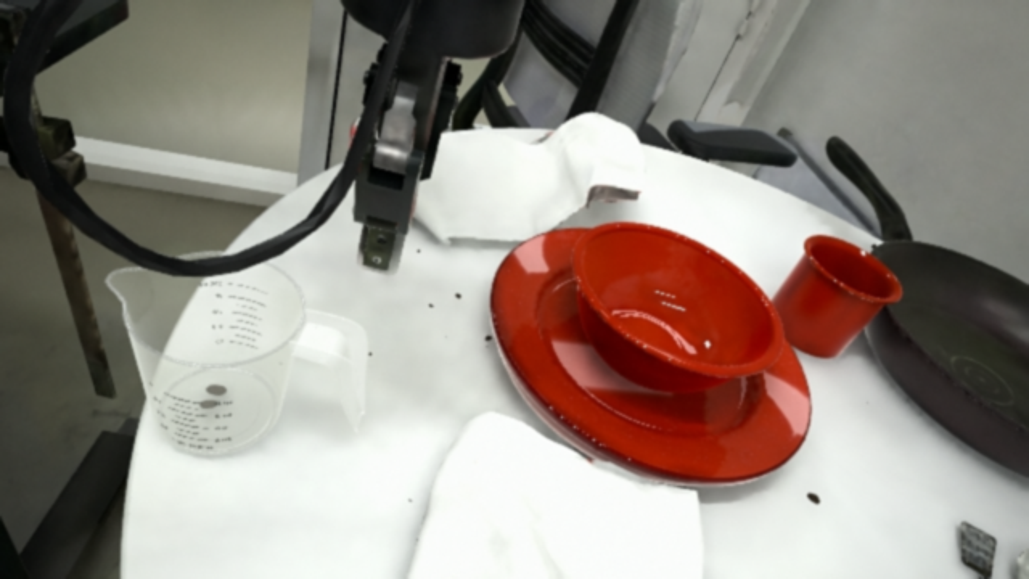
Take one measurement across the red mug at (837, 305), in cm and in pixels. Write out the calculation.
True size ≈ 8.0 cm
Endpoints: (796, 264), (862, 329)
Apparent size = √((862 − 796)² + (329 − 264)²) = 93 px
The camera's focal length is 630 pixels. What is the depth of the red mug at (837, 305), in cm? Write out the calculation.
Depth = focal length × true size / apparent size = 630 × 8.0 / 93 = 54.2 cm
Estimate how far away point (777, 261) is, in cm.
71.1
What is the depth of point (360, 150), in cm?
19.7
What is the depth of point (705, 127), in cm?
102.9
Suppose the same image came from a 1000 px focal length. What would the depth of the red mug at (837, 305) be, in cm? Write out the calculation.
Depth = focal length × true size / apparent size = 1000 × 8.0 / 93 = 86.0 cm
